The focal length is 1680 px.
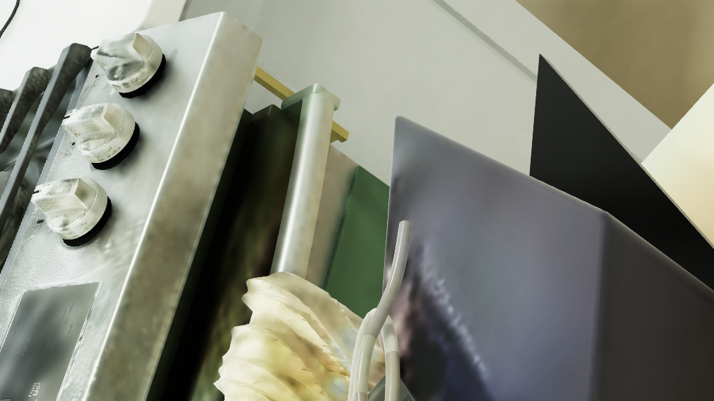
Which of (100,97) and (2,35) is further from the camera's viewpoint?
(2,35)

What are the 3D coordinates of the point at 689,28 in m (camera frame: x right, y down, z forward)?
(0.481, -0.250, 2.437)

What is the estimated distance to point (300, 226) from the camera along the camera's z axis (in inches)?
52.47

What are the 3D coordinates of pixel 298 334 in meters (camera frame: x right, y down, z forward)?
(-0.044, 0.101, 1.267)

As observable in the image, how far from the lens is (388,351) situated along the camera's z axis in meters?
0.946

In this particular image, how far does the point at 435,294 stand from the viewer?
0.958m

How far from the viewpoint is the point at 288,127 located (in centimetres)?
145.8

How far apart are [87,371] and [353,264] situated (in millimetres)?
332

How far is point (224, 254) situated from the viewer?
1.373 m

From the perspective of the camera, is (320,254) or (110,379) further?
(320,254)

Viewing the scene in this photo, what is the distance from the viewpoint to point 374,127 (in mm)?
1630

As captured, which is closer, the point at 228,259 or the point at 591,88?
the point at 228,259

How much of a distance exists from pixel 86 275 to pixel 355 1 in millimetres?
519

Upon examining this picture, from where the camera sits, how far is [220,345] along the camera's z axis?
1.341 meters

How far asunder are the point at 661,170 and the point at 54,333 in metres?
0.457

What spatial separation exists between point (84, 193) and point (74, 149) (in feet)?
0.354

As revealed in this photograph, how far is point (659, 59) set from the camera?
8.046ft
